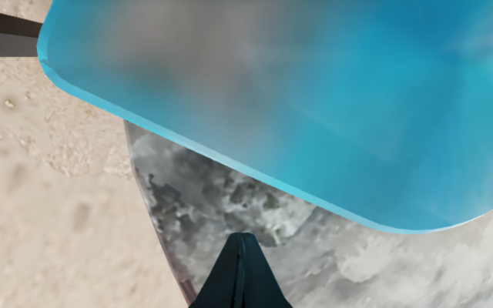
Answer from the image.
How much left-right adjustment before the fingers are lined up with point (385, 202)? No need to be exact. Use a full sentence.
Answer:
The lateral move that lines the hand up with point (385, 202) is 0.06 m to the right.
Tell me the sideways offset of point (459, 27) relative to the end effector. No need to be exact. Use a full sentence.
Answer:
Relative to the jaws, the side-to-side position of point (459, 27) is 0.08 m to the right.
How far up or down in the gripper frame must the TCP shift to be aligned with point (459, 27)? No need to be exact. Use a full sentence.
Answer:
According to the wrist camera, point (459, 27) sits relative to the claw's center line at 0.05 m up.
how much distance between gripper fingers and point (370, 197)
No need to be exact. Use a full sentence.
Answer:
From the end effector fingertips to point (370, 197) it is 0.07 m.
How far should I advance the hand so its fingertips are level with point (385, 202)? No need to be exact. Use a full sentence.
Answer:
The approach-axis offset between the TCP and point (385, 202) is 0.04 m.
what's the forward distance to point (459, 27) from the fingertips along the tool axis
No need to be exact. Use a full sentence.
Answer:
The along-axis distance from the fingertips to point (459, 27) works out to 0.06 m.
